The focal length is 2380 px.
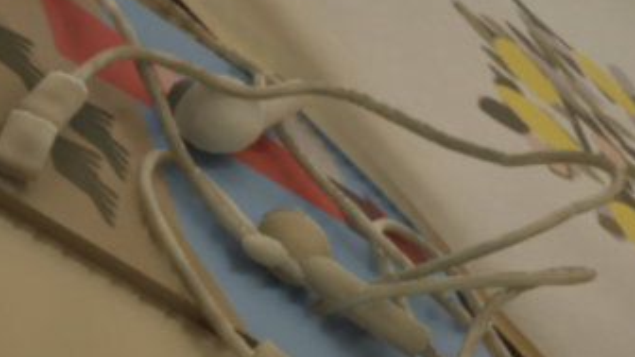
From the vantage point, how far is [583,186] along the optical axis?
0.527 metres

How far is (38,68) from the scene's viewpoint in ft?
1.180

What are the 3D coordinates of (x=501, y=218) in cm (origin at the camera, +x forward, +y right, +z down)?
(46.0, 3.6, 0.8)

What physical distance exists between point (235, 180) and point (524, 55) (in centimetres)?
21.4

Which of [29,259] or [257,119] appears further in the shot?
[257,119]

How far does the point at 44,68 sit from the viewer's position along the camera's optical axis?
36.1 centimetres

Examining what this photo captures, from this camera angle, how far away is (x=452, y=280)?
0.354 metres

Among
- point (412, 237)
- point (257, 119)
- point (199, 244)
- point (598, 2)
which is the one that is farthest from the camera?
point (598, 2)

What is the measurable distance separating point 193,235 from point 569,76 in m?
0.267

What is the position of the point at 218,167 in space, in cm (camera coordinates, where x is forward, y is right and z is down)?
(38.1, -1.6, -0.2)

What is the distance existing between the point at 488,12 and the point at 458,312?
20.3 cm

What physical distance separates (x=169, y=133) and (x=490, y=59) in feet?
0.671

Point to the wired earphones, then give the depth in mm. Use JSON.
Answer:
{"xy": [265, 354], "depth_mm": 325}

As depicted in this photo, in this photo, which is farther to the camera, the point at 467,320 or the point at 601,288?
the point at 601,288

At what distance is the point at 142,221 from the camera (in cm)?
34.1

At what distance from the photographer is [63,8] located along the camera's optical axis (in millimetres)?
388

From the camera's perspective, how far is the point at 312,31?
18.18 inches

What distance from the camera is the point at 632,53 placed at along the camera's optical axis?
68.9 cm
